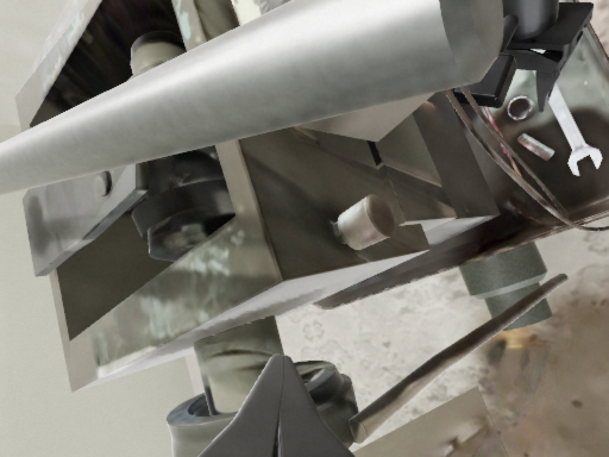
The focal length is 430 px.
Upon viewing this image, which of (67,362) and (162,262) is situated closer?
(67,362)

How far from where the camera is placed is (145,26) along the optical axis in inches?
13.06

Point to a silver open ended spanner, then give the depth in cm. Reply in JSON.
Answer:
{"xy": [566, 118], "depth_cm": 48.9}

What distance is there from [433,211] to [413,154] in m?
0.053

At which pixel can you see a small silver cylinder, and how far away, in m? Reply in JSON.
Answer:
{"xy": [539, 146], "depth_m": 0.503}

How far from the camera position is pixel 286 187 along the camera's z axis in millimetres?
233

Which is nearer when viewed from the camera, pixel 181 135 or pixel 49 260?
pixel 181 135

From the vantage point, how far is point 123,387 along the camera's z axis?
1826mm

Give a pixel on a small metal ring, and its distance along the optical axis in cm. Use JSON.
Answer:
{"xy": [518, 108], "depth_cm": 52.3}

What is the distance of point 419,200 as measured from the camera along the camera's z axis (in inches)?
13.14

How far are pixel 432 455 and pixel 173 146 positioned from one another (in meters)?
1.221

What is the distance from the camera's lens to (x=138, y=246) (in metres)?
0.437

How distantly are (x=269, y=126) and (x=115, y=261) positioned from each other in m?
0.396

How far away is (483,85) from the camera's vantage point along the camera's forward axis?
1.230ft

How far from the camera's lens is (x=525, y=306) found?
1.836ft

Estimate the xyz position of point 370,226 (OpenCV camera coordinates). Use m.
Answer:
(0.035, -0.001, 0.229)

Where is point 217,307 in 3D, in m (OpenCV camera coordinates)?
(-0.048, 0.043, 0.236)

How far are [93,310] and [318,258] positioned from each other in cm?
25.7

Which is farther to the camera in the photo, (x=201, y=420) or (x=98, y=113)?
(x=201, y=420)

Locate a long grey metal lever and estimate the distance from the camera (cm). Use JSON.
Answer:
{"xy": [267, 88], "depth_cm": 5.5}

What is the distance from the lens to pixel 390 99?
0.051 meters
